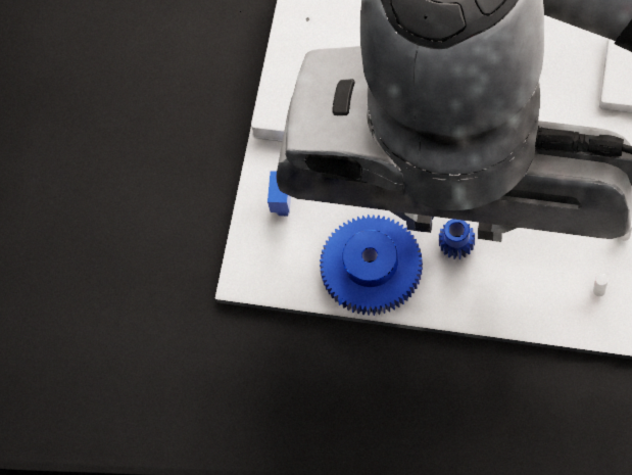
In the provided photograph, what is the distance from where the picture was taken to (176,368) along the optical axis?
103.1cm

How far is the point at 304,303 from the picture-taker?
1.03m

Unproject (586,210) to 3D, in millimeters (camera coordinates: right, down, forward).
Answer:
(147, -14, 925)

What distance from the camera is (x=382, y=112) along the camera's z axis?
33.19 inches

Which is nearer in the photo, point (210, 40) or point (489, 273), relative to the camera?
point (489, 273)

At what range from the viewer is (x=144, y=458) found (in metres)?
1.01

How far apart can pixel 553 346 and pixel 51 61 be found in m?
0.38

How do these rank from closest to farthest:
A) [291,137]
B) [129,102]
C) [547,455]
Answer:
[291,137], [547,455], [129,102]

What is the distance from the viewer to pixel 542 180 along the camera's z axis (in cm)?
90.0

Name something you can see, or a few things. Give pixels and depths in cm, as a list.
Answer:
- large blue round gear (384, 243): 102.2 cm
- small blue gear (446, 237): 102.0 cm

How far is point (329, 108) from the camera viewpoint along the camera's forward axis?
89.0cm

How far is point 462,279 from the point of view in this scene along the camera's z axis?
103.1 cm

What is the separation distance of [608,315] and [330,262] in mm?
170

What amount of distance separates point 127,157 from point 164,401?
16.7cm

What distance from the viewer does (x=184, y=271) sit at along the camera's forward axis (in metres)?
1.05

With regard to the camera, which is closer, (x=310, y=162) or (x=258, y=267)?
(x=310, y=162)

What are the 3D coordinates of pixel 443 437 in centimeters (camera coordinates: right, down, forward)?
(7.5, 11.8, 100.0)

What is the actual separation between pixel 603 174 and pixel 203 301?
277 mm
